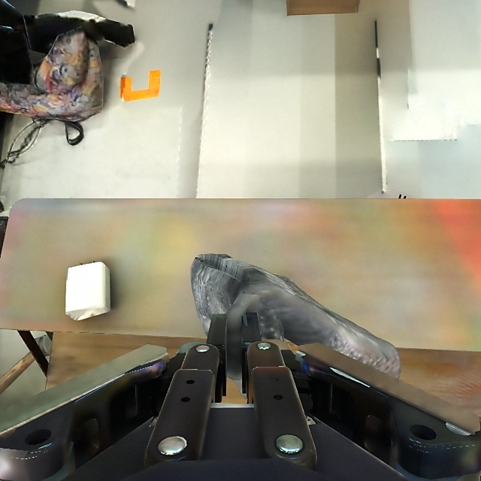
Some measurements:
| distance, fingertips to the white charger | 24.2 cm. |
